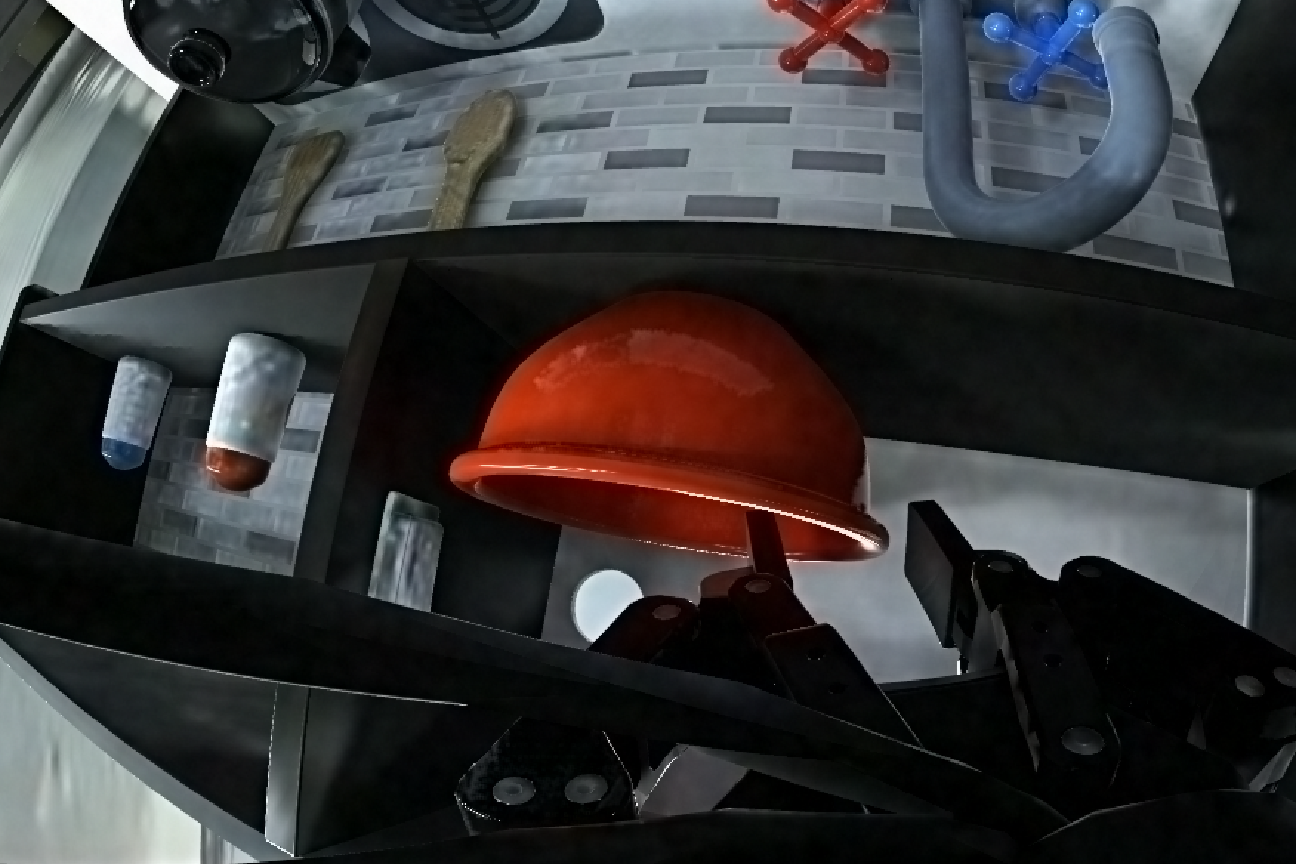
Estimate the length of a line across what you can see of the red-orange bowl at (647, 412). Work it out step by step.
Actual size: about 8.0 cm
Opposite edges: (501, 389), (866, 450)
Apparent size = sqrt((866 - 501)^2 + (450 - 389)^2) = 370 px
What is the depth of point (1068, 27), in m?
0.180
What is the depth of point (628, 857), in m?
0.024
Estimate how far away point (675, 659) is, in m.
0.118
